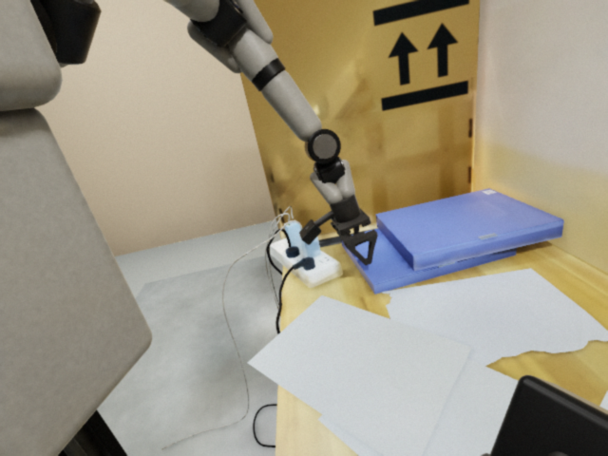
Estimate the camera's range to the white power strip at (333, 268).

723 millimetres

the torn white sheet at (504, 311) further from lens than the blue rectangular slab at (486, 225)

nope

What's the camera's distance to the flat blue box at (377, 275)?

666 millimetres

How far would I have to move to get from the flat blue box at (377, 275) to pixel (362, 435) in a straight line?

321 millimetres

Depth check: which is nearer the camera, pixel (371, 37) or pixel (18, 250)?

pixel (18, 250)

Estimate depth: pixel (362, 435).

400 millimetres

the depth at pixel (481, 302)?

568 millimetres

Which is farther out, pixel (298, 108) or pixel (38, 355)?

pixel (298, 108)

